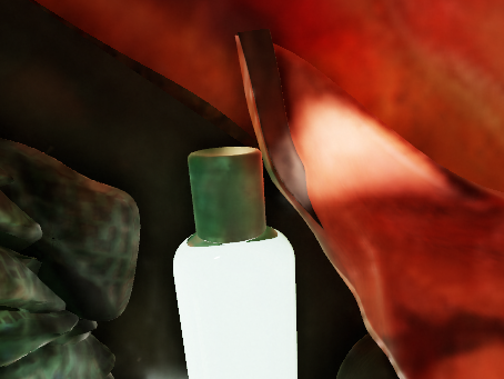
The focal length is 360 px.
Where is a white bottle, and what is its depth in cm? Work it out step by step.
Position in the image: (249, 349)
Opposite edges: (185, 352), (296, 341)
Size in the image = sqrt((296 - 185)^2 + (352 - 341)^2) = 112 px
Actual size: about 3.7 cm
Distance = focal length * actual size / size in the image = 360 * 3.7 / 112 = 11.9 cm
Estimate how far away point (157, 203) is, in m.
0.121
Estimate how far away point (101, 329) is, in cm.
12.9
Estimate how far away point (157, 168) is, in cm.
11.8
